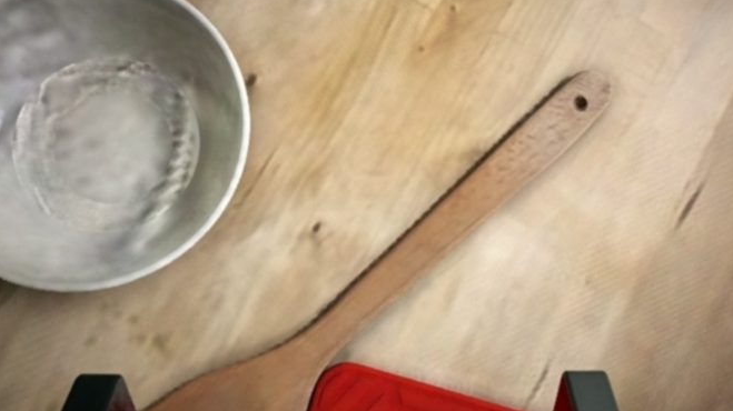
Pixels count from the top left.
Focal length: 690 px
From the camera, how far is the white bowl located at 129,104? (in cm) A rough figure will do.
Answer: 35 cm.
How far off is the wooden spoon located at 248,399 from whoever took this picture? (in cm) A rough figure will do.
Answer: 34 cm.
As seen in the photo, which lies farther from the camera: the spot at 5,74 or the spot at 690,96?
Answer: The spot at 690,96.
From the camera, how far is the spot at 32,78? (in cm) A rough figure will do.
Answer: 34 cm.
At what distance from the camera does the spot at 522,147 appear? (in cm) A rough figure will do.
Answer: 36 cm.
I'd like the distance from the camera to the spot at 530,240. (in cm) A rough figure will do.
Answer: 36 cm.
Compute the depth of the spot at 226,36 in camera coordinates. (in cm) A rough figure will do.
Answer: 37 cm.
